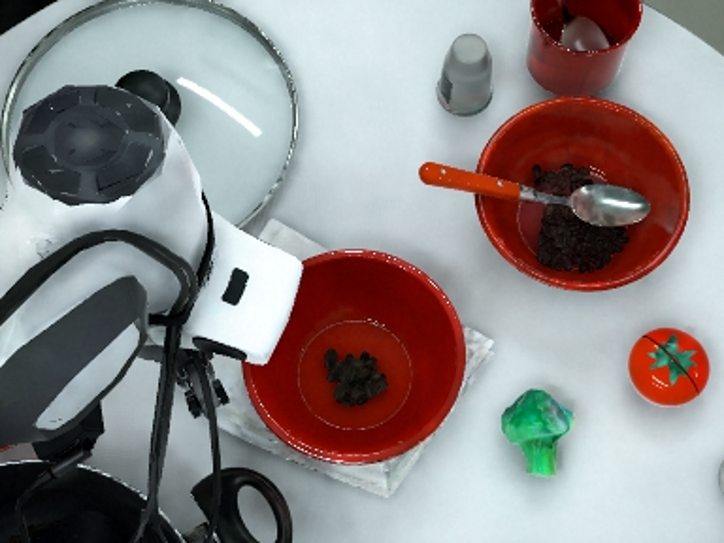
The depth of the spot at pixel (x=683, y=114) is 1.109 metres.
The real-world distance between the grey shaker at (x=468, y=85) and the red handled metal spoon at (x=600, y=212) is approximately 0.144 metres.
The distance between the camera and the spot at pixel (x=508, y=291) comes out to 1.056 metres.
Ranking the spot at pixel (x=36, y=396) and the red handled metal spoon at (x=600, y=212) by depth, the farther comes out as the red handled metal spoon at (x=600, y=212).
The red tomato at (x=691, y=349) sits 0.990 metres from the camera.
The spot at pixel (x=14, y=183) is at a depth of 0.613 metres.
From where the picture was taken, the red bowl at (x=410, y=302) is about 1.015 metres away.
